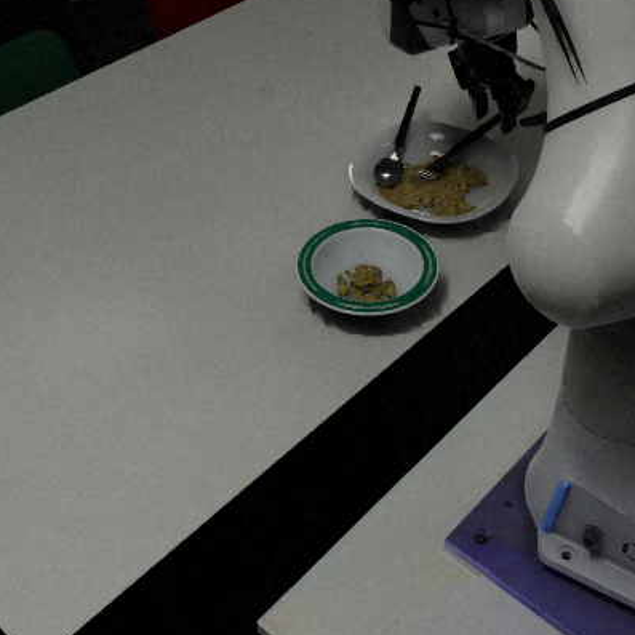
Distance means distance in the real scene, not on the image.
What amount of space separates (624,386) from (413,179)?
0.64 meters

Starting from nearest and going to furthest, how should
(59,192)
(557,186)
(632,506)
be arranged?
(557,186) → (632,506) → (59,192)

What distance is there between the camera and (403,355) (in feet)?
3.77

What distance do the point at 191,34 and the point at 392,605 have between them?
1079 millimetres

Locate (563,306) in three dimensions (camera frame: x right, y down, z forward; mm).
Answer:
(160, -8, 662)

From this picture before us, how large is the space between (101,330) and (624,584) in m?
0.62

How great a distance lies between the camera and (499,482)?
3.216 ft

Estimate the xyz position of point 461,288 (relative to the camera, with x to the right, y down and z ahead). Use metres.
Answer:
(0.172, -0.035, 1.217)

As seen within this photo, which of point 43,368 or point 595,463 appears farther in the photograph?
point 43,368

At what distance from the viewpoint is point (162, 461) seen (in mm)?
1048

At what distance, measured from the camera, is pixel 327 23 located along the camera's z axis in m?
1.69

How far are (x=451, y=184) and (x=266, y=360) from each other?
0.38 meters

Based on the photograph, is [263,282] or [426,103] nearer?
[263,282]

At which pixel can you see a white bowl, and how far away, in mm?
(491, 159), 1354 mm

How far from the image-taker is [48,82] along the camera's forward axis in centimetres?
165.7

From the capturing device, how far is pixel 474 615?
899 millimetres

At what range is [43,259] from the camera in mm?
1268

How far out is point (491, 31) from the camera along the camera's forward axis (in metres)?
1.10
